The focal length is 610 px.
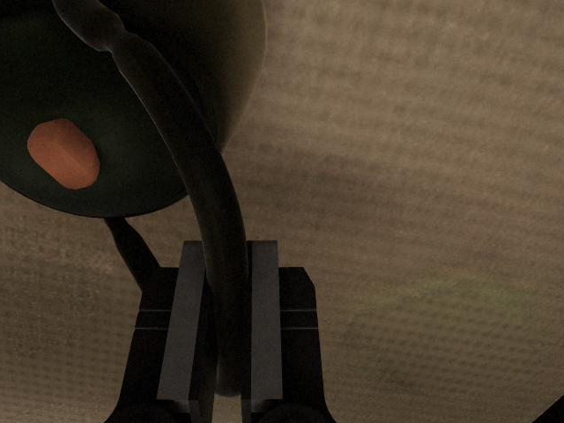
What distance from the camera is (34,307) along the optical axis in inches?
14.54

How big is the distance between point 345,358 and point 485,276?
0.363 feet

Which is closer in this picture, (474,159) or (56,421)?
(474,159)

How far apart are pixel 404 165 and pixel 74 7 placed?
200mm

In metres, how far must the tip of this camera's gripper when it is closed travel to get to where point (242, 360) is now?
0.025

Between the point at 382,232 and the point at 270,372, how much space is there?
23.5 centimetres

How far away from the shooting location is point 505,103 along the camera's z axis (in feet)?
0.897

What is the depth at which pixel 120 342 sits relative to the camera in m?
0.395

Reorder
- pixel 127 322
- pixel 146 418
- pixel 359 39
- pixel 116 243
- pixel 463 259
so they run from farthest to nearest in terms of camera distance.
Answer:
pixel 127 322 → pixel 463 259 → pixel 359 39 → pixel 116 243 → pixel 146 418

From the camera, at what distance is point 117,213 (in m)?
0.187

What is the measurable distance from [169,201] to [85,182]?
0.117 feet

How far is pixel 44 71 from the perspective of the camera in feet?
0.492

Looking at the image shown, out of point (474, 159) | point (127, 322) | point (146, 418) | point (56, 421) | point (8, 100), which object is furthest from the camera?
point (56, 421)

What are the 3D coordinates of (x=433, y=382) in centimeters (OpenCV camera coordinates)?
(10.6, 12.0, 43.1)

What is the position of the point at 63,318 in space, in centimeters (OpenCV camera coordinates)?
(-13.5, 6.6, 37.7)

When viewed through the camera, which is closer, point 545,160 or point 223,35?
point 223,35

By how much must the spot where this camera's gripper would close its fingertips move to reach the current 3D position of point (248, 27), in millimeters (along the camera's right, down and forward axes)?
(0, -72, 59)

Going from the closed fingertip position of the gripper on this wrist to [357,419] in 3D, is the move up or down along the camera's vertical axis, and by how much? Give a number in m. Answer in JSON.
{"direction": "down", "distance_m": 0.141}

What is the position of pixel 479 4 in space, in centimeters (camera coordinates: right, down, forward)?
(7.7, -8.1, 24.2)

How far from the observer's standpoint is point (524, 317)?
38.1 cm

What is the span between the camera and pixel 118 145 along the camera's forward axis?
164mm

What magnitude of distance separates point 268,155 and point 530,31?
4.87 inches

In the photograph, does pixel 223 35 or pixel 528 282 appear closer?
pixel 223 35

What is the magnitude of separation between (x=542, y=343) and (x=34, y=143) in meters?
0.354

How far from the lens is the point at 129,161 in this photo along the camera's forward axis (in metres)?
0.168

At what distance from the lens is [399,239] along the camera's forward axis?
33.2 cm

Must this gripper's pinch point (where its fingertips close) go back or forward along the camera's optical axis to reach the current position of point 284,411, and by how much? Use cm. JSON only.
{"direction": "back", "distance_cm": 3.2}
